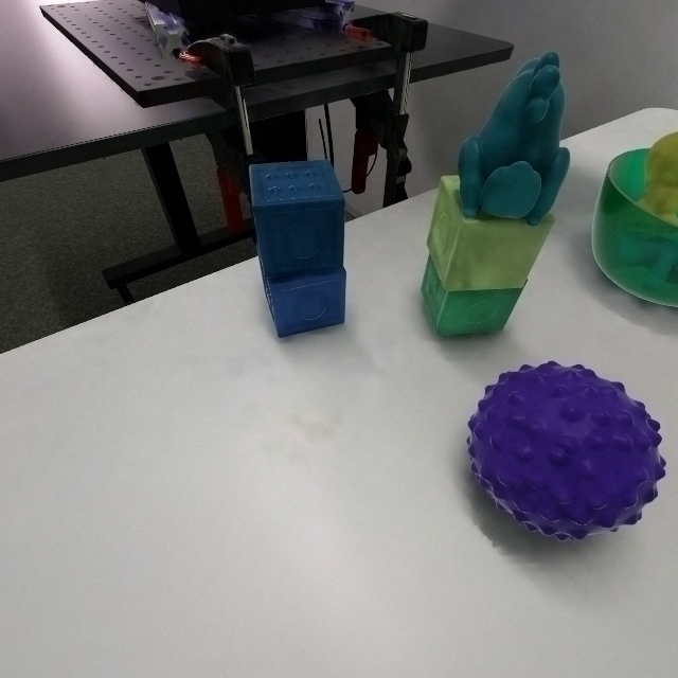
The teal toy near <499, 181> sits 0.194m from the camera.
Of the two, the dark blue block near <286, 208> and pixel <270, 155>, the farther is pixel <270, 155>.
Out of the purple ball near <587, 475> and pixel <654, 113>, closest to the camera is the purple ball near <587, 475>.
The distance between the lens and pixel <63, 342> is 0.291m.
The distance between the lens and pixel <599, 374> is 0.279m.
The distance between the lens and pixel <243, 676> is 0.168m.
